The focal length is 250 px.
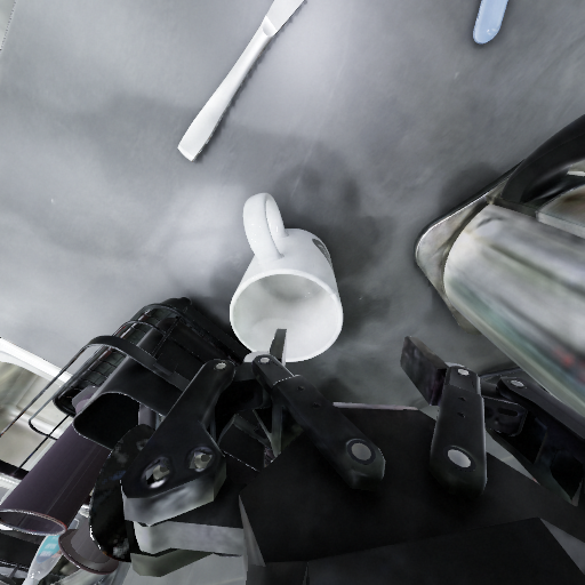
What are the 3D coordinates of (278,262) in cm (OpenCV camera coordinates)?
(-1.0, -2.2, 17.8)

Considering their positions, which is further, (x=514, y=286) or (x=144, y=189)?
(x=144, y=189)

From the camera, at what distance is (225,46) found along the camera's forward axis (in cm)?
18.8

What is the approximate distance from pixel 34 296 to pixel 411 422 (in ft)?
1.447

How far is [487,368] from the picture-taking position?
0.342m

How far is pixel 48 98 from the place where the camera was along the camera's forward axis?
0.210 metres

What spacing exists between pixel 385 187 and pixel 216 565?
0.709 m

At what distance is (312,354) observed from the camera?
0.667 ft

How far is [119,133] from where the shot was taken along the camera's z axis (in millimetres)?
220

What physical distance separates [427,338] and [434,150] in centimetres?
22.0

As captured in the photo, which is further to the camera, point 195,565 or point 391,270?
point 195,565

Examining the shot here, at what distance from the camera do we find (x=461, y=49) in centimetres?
18.3

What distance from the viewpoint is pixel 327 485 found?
0.060m

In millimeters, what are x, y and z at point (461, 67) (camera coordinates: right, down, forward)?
(129, -172, 188)

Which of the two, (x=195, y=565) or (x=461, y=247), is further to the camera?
(x=195, y=565)

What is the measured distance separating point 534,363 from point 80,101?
0.404m

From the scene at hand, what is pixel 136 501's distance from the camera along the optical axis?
5.4 centimetres
